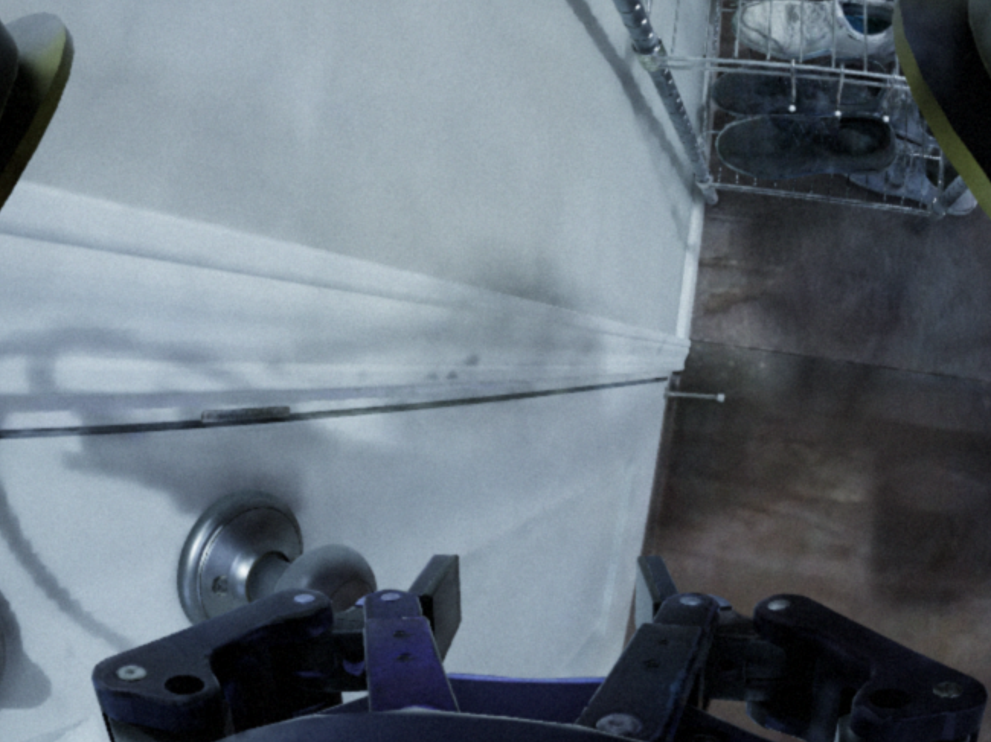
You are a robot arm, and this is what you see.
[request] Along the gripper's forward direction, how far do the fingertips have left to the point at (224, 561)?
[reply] 3.1 cm or so.
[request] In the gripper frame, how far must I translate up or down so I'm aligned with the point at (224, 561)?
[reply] Move 1.0 cm down.
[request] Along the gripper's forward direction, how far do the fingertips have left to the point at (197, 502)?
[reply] 2.8 cm or so.
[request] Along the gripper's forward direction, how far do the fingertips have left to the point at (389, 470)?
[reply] 14.8 cm or so.
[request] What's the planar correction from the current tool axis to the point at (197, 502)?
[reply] Shift 13.4 cm left and 1.3 cm up.
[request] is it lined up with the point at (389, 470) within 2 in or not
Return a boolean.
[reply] False
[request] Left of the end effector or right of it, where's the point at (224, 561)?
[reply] Going by the photo, left.
